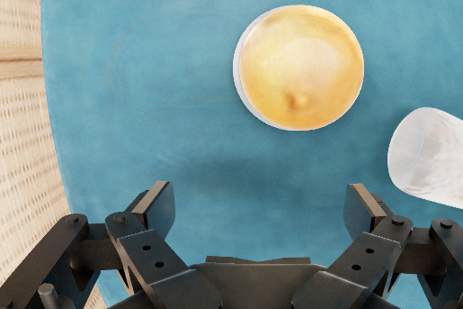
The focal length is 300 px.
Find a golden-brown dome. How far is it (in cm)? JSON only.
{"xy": [325, 68], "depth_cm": 15.8}
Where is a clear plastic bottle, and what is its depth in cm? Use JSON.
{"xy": [449, 170], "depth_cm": 15.7}
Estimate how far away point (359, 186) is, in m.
0.136
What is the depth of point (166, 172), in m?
0.216
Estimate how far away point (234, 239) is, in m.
0.227
